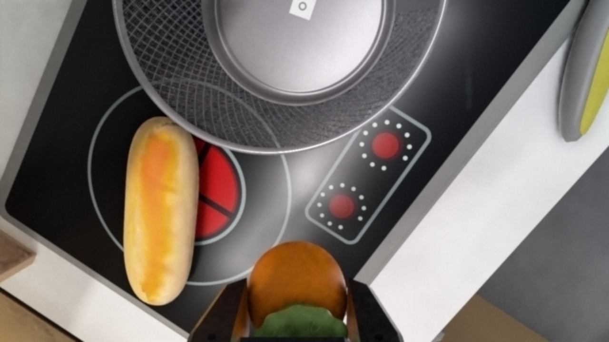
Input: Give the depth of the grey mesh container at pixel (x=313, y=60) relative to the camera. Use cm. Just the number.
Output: 21.5
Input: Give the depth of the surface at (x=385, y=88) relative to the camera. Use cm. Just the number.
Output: 17.5
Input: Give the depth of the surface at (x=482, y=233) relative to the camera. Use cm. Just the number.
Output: 22.7
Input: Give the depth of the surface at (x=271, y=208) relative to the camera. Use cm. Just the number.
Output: 24.1
